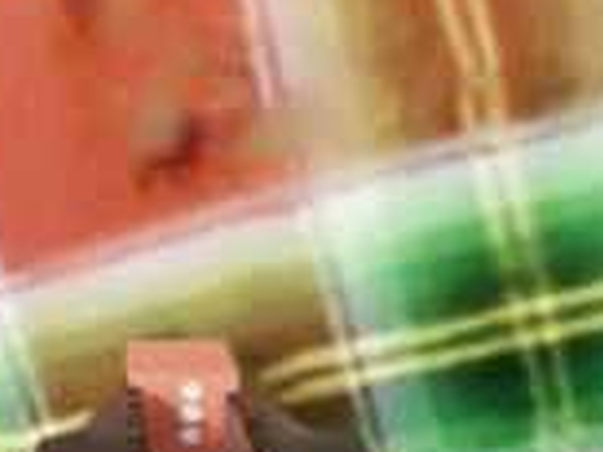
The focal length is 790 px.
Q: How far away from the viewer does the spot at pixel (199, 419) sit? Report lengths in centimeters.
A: Depth: 11.8 centimeters.
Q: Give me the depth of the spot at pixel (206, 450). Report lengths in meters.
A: Roughly 0.119 meters from the viewpoint.
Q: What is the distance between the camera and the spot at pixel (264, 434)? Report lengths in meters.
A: 0.098 meters.
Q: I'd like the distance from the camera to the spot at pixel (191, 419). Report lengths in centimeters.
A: Roughly 11.8 centimeters.
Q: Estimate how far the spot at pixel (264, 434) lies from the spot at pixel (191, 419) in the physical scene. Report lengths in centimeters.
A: roughly 2.3 centimeters
